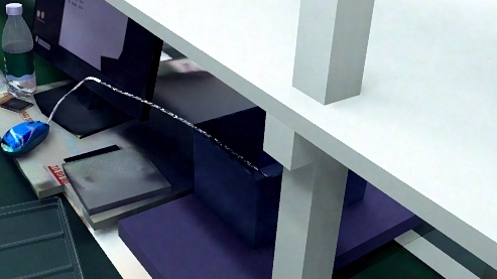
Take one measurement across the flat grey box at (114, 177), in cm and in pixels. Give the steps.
Physical size ≈ 16.5 cm
Endpoints: (74, 190), (155, 166)
Size in the image = √((155 − 74)² + (190 − 166)²) = 84 px
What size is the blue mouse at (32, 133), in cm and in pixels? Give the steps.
Physical size ≈ 11.3 cm
Endpoints: (2, 148), (49, 125)
Size in the image = √((49 − 2)² + (148 − 125)²) = 52 px
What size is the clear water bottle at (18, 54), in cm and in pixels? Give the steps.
Physical size ≈ 21.0 cm
Endpoints: (15, 15), (22, 98)
Size in the image = √((22 − 15)² + (98 − 15)²) = 83 px
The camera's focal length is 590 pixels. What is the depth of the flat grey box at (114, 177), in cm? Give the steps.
Depth = focal length × physical size ÷ size in the image = 590 × 16.5 ÷ 84 = 115.9 cm
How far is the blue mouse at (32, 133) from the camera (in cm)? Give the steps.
Depth = focal length × physical size ÷ size in the image = 590 × 11.3 ÷ 52 = 128.2 cm
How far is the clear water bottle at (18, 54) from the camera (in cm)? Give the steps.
Depth = focal length × physical size ÷ size in the image = 590 × 21.0 ÷ 83 = 149.3 cm
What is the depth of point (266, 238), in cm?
105.5
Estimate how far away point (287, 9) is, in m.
0.75
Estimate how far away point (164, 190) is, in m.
1.17
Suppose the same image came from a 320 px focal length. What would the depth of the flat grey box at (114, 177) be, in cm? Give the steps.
Depth = focal length × physical size ÷ size in the image = 320 × 16.5 ÷ 84 = 62.9 cm
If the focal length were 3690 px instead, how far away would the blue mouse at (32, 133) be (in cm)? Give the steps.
Depth = focal length × physical size ÷ size in the image = 3690 × 11.3 ÷ 52 = 801.9 cm
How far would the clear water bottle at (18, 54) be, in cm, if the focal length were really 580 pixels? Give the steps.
Depth = focal length × physical size ÷ size in the image = 580 × 21.0 ÷ 83 = 146.7 cm
